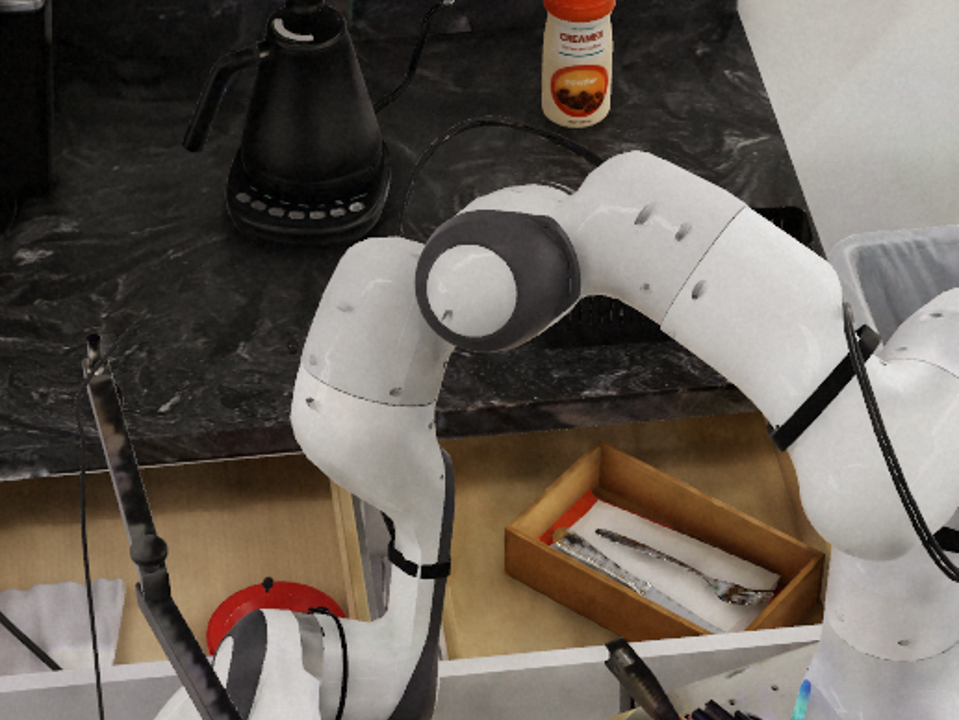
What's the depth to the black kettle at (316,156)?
2.83 m
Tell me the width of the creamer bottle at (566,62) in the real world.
0.07 m
